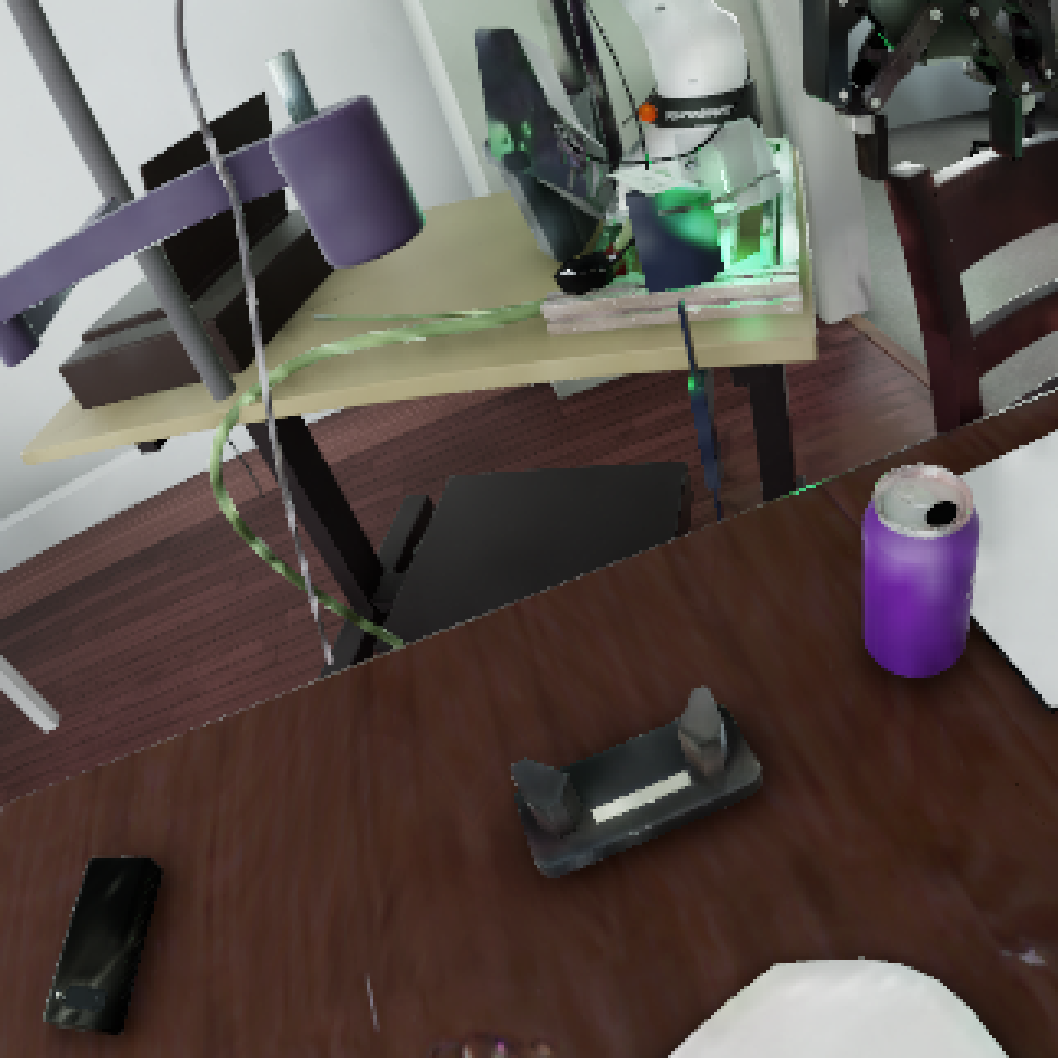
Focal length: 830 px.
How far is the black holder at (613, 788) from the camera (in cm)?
47.4
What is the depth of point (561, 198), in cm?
92.6
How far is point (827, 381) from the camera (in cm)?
195.6
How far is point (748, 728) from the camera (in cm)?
48.0
